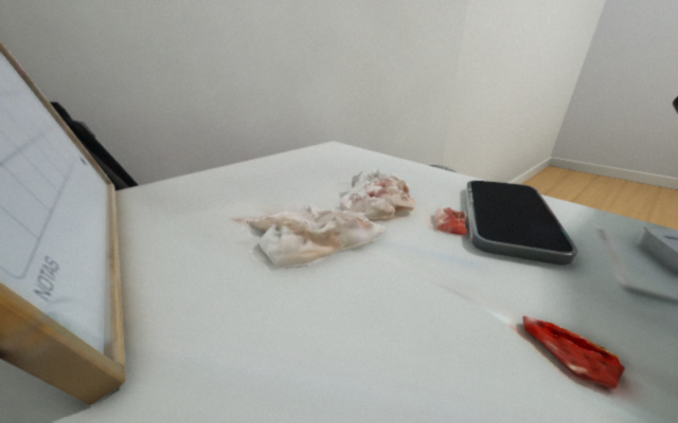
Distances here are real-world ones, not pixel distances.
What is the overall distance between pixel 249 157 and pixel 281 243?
0.542 m

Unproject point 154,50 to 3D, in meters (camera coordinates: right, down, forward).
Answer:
(-0.363, -0.317, 0.507)

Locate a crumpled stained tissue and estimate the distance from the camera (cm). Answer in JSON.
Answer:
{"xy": [374, 187], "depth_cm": 29.7}

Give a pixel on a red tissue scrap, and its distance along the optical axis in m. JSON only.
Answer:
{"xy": [558, 341], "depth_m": 0.145}

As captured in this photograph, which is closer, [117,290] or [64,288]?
[64,288]

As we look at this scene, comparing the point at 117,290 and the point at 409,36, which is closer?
the point at 117,290

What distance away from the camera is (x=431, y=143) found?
1.220 m

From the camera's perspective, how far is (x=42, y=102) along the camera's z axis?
1.039 ft

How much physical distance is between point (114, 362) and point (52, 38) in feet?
1.912

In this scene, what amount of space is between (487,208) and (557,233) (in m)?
0.061

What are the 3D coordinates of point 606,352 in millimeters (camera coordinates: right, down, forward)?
(142, 75, 137)

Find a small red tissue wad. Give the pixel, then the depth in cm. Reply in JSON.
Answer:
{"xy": [453, 222], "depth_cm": 25.4}

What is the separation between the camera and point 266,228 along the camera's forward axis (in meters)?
0.264

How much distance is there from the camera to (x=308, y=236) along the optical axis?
22.8 centimetres

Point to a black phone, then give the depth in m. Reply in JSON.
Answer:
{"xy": [494, 209], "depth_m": 0.271}

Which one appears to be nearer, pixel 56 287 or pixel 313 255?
pixel 56 287

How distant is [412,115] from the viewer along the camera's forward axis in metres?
1.064

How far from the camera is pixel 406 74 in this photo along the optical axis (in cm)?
95.9

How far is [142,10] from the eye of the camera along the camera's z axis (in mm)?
478

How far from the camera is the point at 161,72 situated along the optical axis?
1.724 feet

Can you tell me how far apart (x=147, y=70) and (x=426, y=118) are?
0.987m
